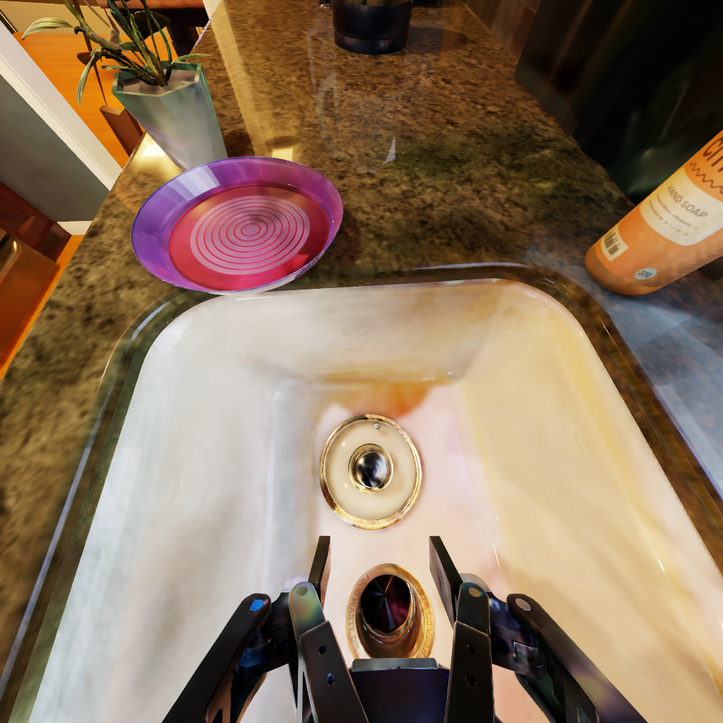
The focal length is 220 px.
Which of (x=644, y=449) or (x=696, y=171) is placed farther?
(x=644, y=449)

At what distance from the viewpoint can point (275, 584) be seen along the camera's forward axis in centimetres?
28.5

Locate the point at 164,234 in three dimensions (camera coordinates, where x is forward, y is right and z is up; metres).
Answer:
(0.211, -0.192, 0.124)

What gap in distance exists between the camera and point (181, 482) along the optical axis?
0.195 metres

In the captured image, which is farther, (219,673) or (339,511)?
(339,511)

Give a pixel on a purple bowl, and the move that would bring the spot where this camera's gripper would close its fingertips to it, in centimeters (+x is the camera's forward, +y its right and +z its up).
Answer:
(195, 207), offset (8.0, -18.9, 28.9)

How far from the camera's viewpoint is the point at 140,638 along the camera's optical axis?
151 mm

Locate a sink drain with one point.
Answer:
(404, 621)

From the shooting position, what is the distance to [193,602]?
0.192 metres

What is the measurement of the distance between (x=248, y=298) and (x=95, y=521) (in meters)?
0.199

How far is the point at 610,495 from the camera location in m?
0.183

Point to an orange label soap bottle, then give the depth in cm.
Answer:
(686,235), 15.0 cm

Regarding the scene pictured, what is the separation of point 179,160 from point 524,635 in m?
0.459

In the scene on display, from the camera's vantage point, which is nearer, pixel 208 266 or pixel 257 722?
pixel 208 266

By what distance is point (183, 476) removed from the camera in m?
0.197

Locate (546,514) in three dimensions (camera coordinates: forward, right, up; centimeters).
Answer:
(24.4, 20.8, -17.2)

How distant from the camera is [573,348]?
0.698 ft

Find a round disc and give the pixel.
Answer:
[373, 462]

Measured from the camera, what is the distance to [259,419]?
33.6 cm

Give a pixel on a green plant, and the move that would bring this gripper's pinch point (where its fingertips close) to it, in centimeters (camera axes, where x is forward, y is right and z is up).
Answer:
(166, 97), offset (4.7, -18.9, 36.6)

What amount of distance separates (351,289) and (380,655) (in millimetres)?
457

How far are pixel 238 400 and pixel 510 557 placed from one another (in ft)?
1.374
